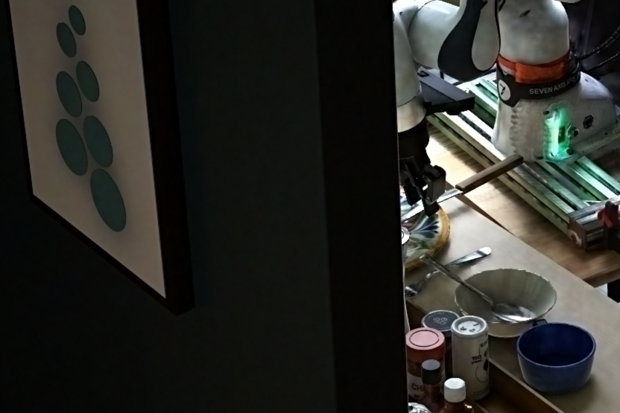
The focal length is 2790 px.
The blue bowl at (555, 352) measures 0.10 m across.
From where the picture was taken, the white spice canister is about 3.72 m away.
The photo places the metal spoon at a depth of 3.93 m.
